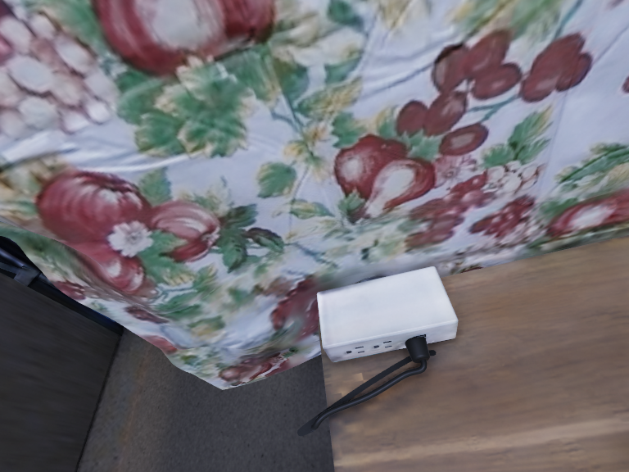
Prompt: For this image, determine the depth of the white box at <355, 325>.
a) 9.0 inches
b) 13.3 inches
Response: b

Prompt: What's the camera's distance to the spot at <156, 107>?
a) 8.1 inches
b) 4.4 inches
Response: a

Prompt: how far away is the spot at <142, 200> from the camera in this shot
a) 6.8 inches
b) 9.8 inches
Response: b

Prompt: Looking at this photo, is the spot at <449, 20> or the spot at <563, 236> farther from where the picture was taken?
a) the spot at <563, 236>
b) the spot at <449, 20>
Response: a

Prompt: The spot at <495, 270>: less than 8 inches from camera?
a) No
b) Yes
Response: a

Prompt: Tell me how far into the scene the spot at <555, 37> sits, measured from the camera.
a) 7.8 inches
b) 16.7 inches
Response: a

Prompt: What's the distance from my viewpoint to the spot at <211, 180>?
a) 5.5 inches
b) 10.0 inches
Response: b

